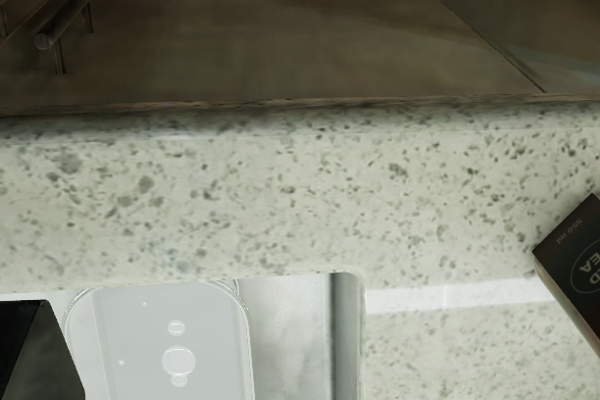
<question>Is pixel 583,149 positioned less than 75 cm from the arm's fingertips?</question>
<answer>yes</answer>
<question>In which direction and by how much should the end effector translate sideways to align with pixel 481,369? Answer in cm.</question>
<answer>Maybe 7.0 cm right.</answer>
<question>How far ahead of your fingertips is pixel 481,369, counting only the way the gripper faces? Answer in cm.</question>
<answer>Close to 24.0 cm.</answer>
